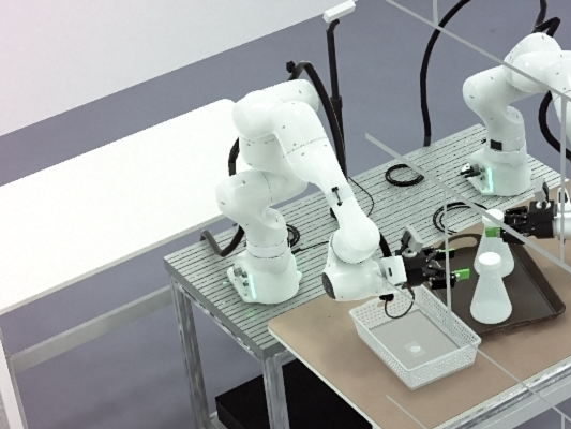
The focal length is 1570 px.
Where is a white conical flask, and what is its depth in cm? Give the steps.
Pixel: (497, 306)
Endpoints: (473, 295), (507, 295)
Size in pixels = 507 - 473 = 34 px
True size ≈ 8.4 cm
Distance from the camera = focal length × true size / size in pixels = 1570 × 8.4 / 34 = 387.9 cm
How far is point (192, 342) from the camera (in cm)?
465.2
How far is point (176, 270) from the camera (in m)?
4.44
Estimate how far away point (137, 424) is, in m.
5.06
